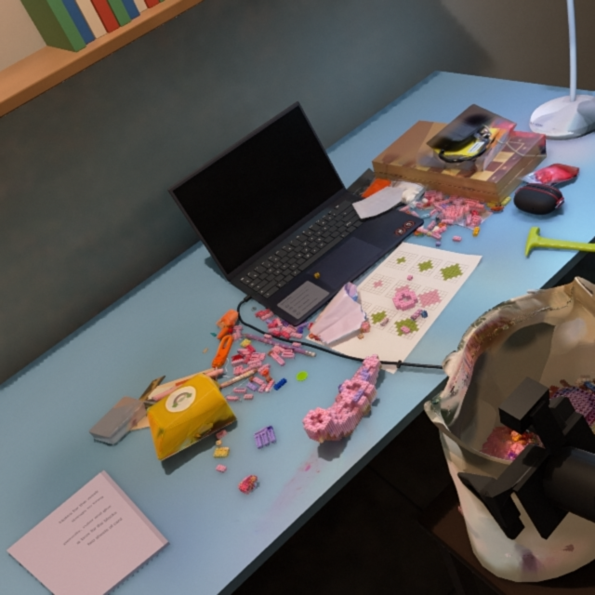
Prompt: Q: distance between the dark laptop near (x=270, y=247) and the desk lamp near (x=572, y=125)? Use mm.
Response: ~650 mm.

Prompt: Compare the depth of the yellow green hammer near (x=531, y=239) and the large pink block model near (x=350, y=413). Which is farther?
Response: The yellow green hammer.

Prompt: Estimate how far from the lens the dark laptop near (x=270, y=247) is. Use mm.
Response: ~1306 mm.

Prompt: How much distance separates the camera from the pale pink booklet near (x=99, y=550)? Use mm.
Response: ~894 mm.

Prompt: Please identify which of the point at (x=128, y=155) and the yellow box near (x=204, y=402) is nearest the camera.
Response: The yellow box near (x=204, y=402).

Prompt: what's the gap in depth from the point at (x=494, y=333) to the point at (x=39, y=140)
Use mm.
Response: ~262 mm.

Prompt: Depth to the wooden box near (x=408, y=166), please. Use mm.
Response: ~1285 mm.

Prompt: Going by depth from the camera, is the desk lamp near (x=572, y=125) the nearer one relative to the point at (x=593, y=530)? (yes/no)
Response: No.

